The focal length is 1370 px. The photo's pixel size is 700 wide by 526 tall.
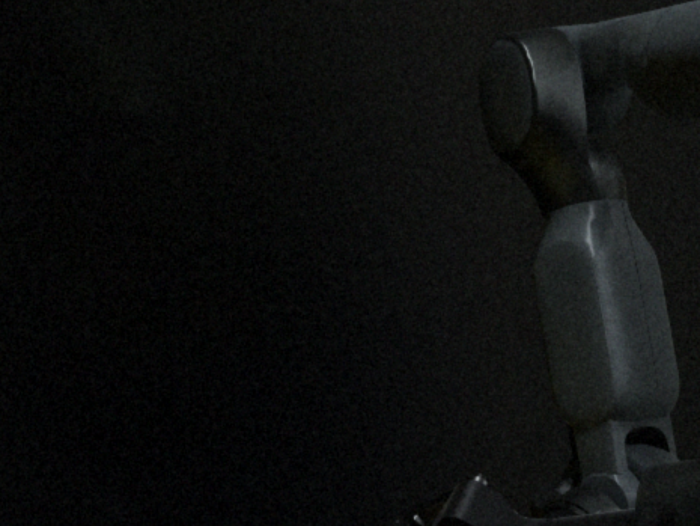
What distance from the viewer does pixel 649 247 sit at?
1159 millimetres

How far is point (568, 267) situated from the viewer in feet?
3.678

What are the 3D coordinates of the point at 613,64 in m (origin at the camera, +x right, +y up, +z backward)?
(0.208, 0.155, -1.105)

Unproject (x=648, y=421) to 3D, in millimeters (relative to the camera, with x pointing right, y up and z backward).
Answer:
(245, -130, -1127)

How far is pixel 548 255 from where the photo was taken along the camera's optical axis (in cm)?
113.7

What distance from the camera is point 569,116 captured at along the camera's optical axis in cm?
113.2

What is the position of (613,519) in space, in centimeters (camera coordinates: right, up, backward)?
(9.9, -9.6, -51.1)

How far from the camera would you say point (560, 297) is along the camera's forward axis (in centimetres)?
112.6

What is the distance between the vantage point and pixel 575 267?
1116 millimetres

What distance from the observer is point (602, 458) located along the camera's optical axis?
1.096m

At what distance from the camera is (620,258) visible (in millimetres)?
1124

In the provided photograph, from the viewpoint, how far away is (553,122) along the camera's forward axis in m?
1.129
